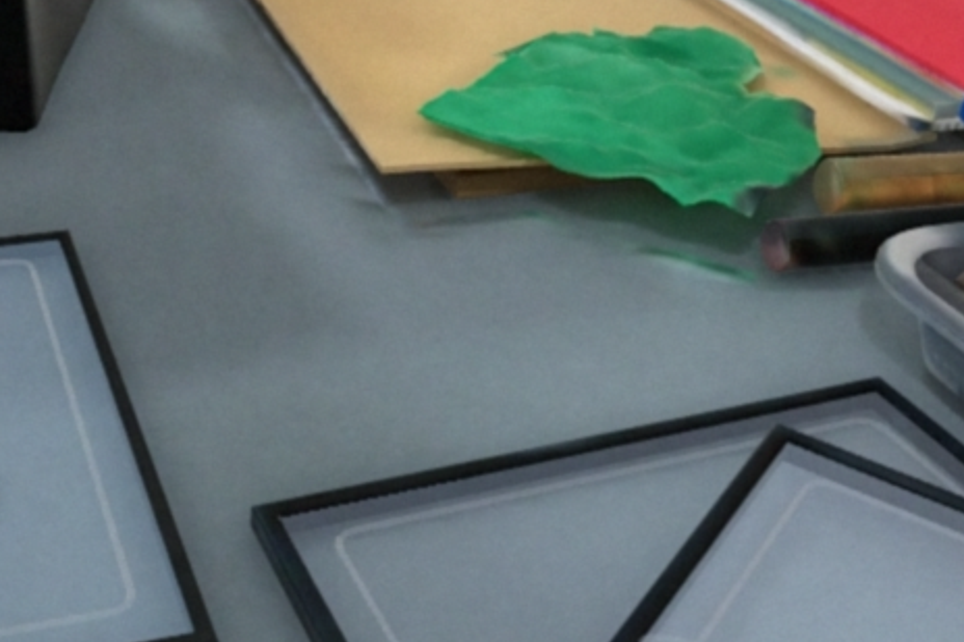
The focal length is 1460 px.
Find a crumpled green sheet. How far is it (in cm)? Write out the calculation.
Pixel: (561, 113)
Endpoints: (502, 60), (820, 151)
Apparent size = sqrt((820 - 502)^2 + (151 - 60)^2) = 331 px
Physical size ≈ 15.0 cm
Distance from the camera = focal length * physical size / apparent size = 1460 * 15.0 / 331 = 66.2 cm
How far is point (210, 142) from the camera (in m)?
0.69
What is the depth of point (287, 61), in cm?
77.9
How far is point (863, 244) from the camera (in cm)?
59.0
